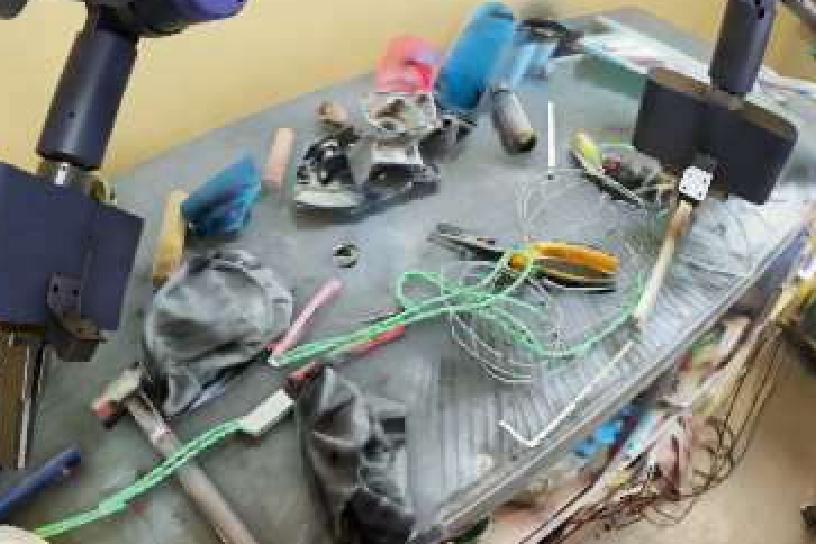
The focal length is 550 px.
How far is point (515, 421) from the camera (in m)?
0.455
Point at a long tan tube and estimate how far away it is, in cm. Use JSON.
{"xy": [662, 270], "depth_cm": 51.7}
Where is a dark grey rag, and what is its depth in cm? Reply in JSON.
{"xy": [336, 421], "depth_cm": 42.8}
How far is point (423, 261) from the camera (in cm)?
58.1
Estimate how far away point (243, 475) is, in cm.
44.1
